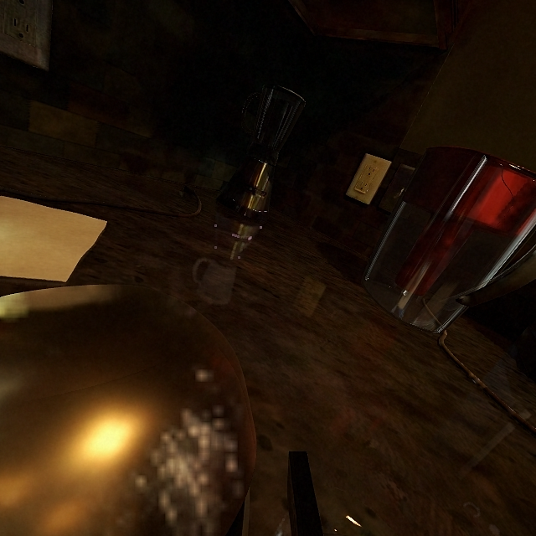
1. In the end effector's frame, what displacement reaches the beige sheet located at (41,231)? Answer in centimetres.
21.8 centimeters left, then 8.9 centimeters up, then 17.2 centimeters forward.
2. Compared with the jaws, is the clear container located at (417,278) on the left or the right?
Right.
3. Determine whether the power cord located at (519,418) is within 70 centimeters of the end-effector fingertips. True or false?
True.
4. fingertips to the clear container, forward component along the approach axis only? Answer in centimetres.
Roughly 28.3 centimeters.
5. Vertical offset of the clear container w.r.t. gripper axis, gripper frame. Answer in centimetres.
2.4 centimeters up.
